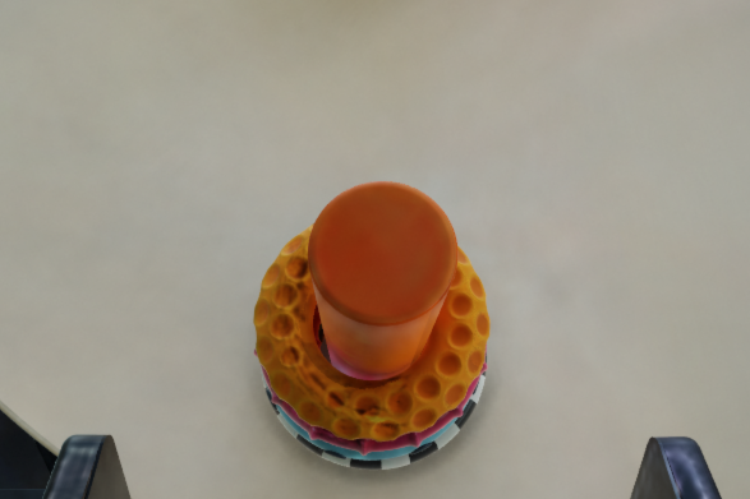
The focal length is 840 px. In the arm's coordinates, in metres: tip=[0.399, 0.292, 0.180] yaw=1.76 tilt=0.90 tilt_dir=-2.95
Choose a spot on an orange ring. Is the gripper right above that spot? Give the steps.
Orange ring: at (322, 396)
Where the gripper would land: (369, 452)
Offset right in the picture ≈ -0.017 m
Offset up in the picture ≈ 0.018 m
Picture right, in the arm's axes = (cos(yaw), sin(yaw)) = (cos(1.76), sin(1.76)) = (-0.188, 0.982)
Picture up, in the arm's axes = (-sin(yaw), cos(yaw)) = (-0.982, -0.188)
Move = offset right × picture right + offset up × picture up = -0.017 × (-0.188, 0.982) + 0.018 × (-0.982, -0.188) = (-0.014, -0.020) m
Goal = tip + move = (0.399, 0.292) + (-0.014, -0.020) = (0.385, 0.272) m
Distance to move = √((-0.014)² + (-0.020)²) = 0.024 m
Lined up (within 0.02 m)? 0.024 ≥ 0.02, so no
